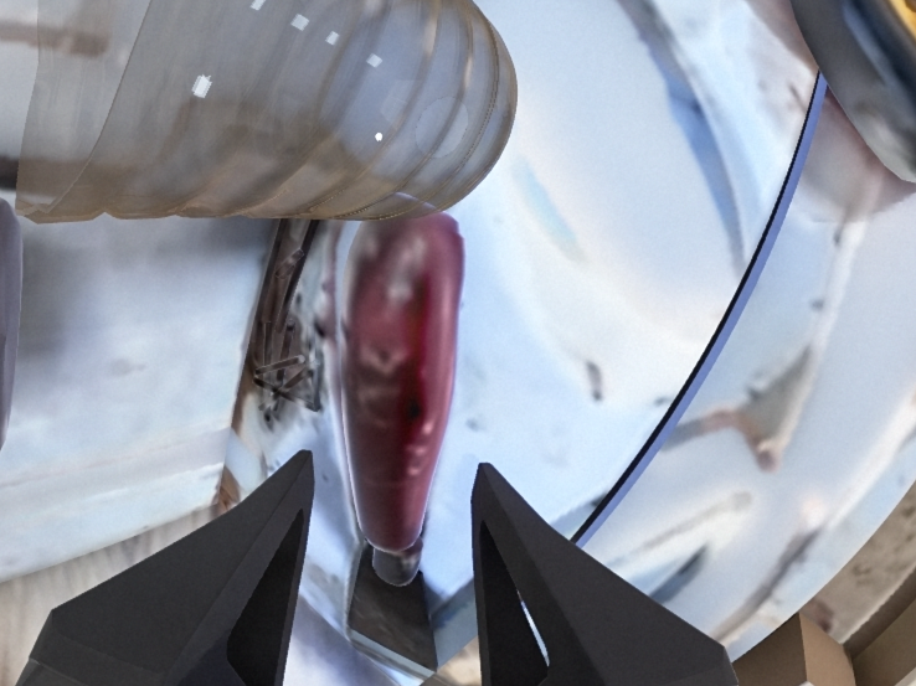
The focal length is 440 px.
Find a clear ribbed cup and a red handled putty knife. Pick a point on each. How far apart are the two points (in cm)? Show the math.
Clear ribbed cup: at (288, 76), depth ≈ 4.2 cm
Red handled putty knife: at (387, 602), depth ≈ 14.5 cm
Difference across the image ≈ 13.4 cm
Depth difference = 14.5 - 4.2 = 10.3 cm
Distance = √(difference across the image² + depth difference²) = √(13.4² + 10.3²) = 16.9 cm
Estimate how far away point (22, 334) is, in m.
0.09
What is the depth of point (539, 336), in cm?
10.8
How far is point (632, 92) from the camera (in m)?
0.09
